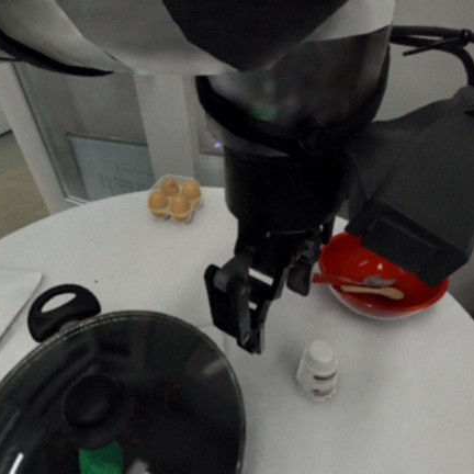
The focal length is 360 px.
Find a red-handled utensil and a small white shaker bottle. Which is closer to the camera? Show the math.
Red-handled utensil: pixel (328, 279), depth ≈ 44.8 cm
Small white shaker bottle: pixel (322, 382), depth ≈ 39.3 cm
Comparison: 39.3 < 44.8
Closer: small white shaker bottle
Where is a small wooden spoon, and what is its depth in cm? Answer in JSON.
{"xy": [390, 293], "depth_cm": 50.2}
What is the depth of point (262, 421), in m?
0.404
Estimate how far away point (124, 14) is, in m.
0.069
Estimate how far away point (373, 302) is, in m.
0.511
